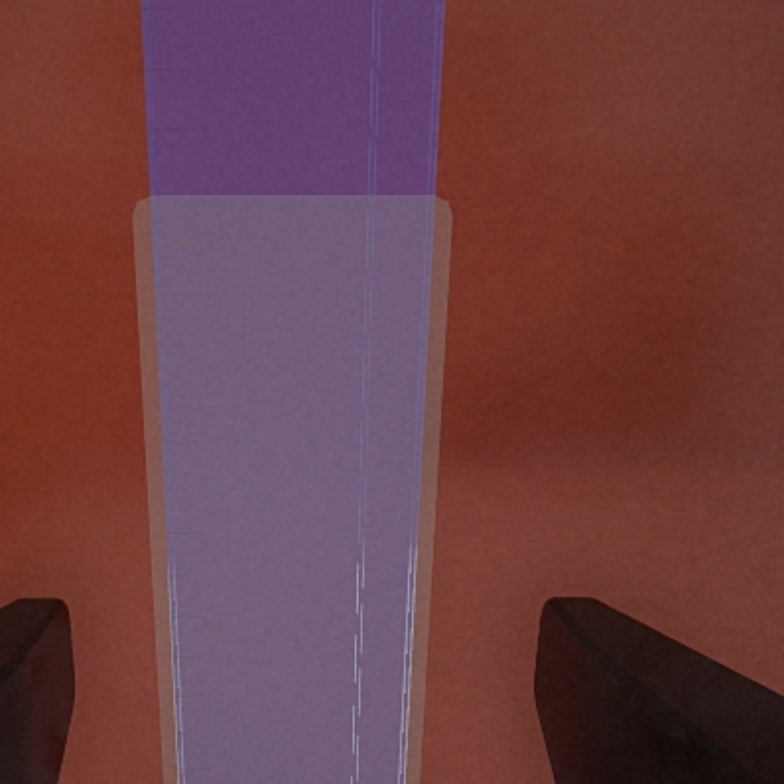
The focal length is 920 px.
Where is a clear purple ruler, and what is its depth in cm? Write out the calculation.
Pixel: (278, 205)
Edge pixels: (143, 437), (438, 437)
Size in the image = 438 − 143 = 295 px
Actual size ≈ 3.2 cm
Depth = focal length × actual size ÷ size in the image = 920 × 3.2 ÷ 295 = 10.0 cm
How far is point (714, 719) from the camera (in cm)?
5.5
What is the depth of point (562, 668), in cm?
7.3
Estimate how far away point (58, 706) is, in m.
0.075
